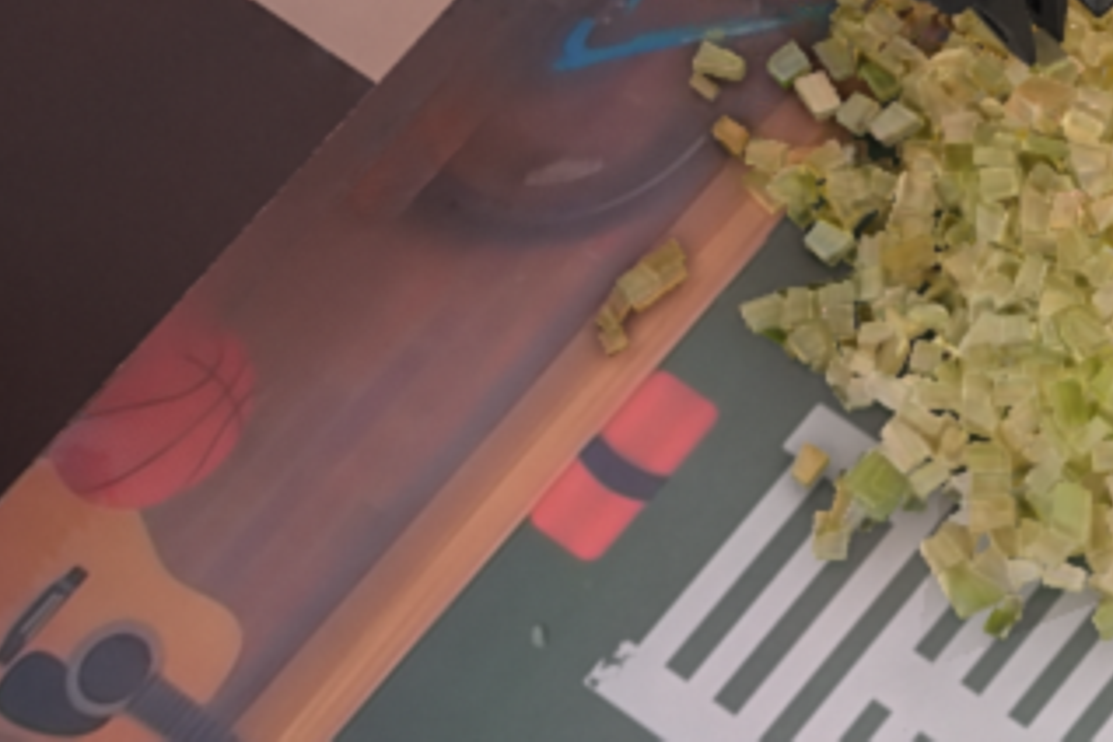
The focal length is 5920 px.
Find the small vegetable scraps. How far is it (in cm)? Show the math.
Location: (663, 278)
Edges: (601, 339), (678, 247)
Apparent size = sqrt((678 - 601)^2 + (339 - 247)^2) = 120 px
Real size ≈ 5.1 cm
Distance from the camera = focal length * real size / apparent size = 5920 * 5.1 / 120 = 251.6 cm
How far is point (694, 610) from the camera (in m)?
2.39
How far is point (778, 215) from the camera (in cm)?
247.2
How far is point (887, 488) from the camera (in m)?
2.40
